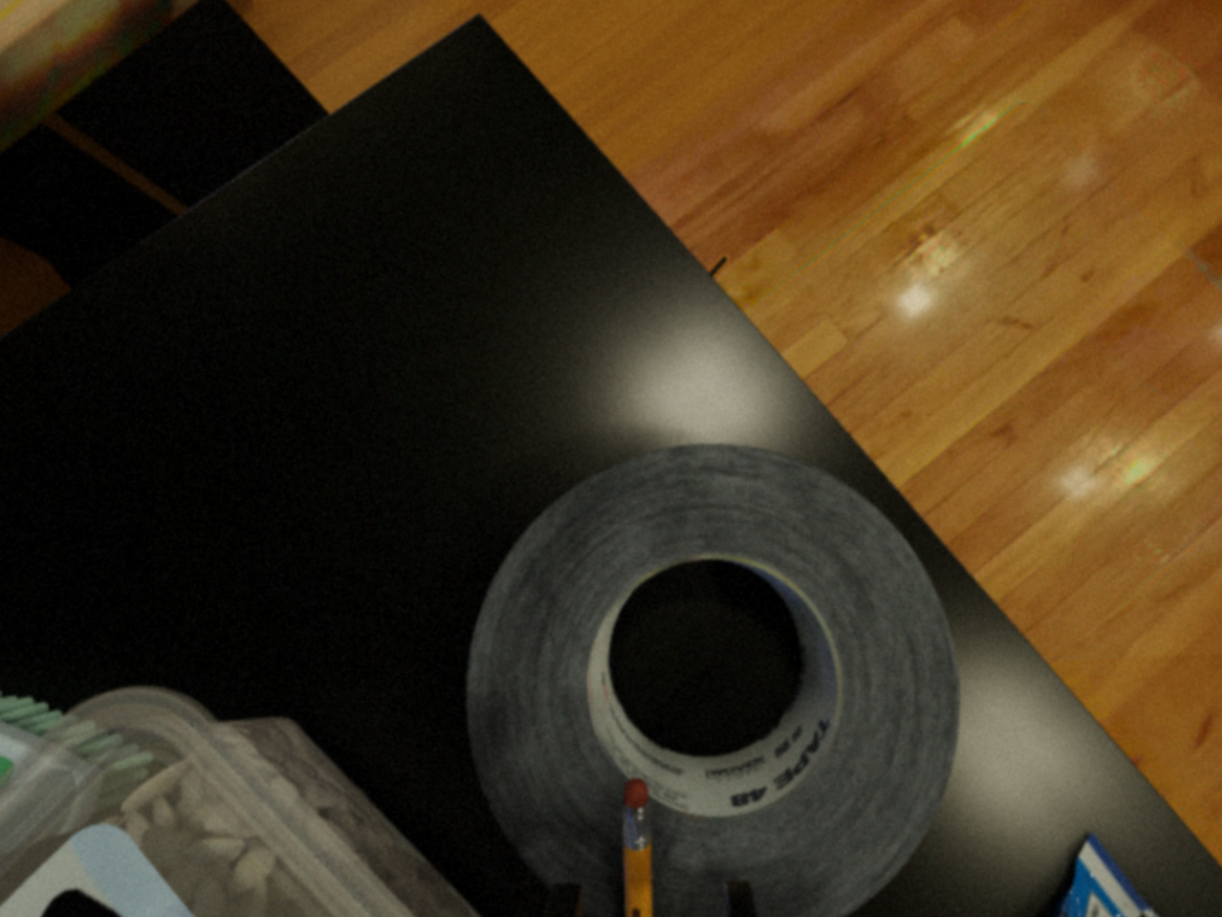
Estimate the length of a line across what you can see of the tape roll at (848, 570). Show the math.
Real span: about 15.4 cm
Opposite edges: (466, 699), (959, 699)
Span in the image = 959 - 466 = 493 px
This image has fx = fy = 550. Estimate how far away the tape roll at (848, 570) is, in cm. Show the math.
Depth = focal length * real span / span in the image = 550 * 15.4 / 493 = 17.2 cm
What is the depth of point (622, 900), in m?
0.17
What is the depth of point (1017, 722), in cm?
21.9
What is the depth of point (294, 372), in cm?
23.5
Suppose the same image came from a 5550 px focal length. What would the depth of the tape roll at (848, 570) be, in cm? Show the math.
Depth = focal length * real span / span in the image = 5550 * 15.4 / 493 = 173.4 cm
